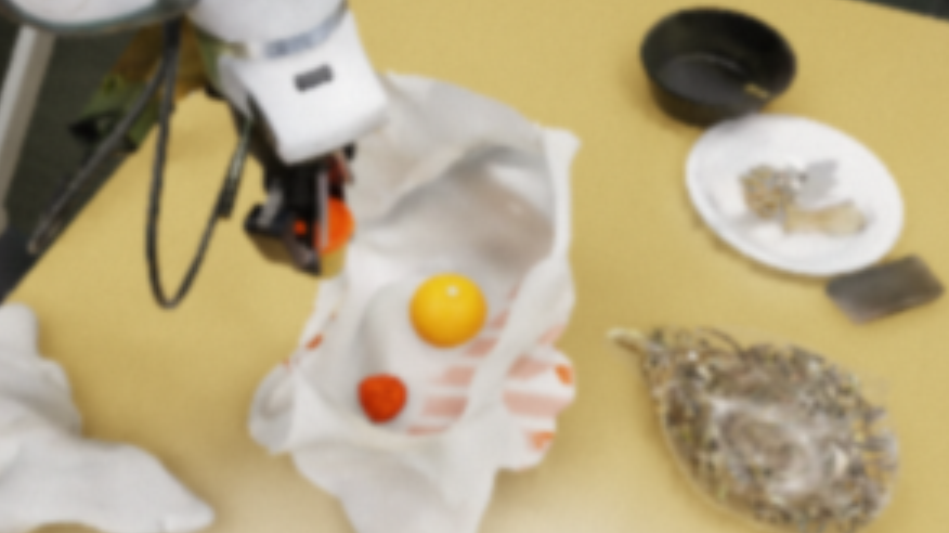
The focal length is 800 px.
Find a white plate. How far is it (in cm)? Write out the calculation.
Position in the image: (836, 206)
Endpoints: (689, 158), (899, 228)
Size in the image = sqrt((899 - 689)^2 + (228 - 158)^2) = 221 px
Actual size: about 22.9 cm
Distance from the camera = focal length * actual size / size in the image = 800 * 22.9 / 221 = 82.9 cm
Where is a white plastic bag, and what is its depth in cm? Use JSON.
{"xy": [430, 463], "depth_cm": 64.7}
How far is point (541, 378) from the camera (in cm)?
66.1
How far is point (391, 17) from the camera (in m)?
1.060
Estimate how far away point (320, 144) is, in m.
0.418
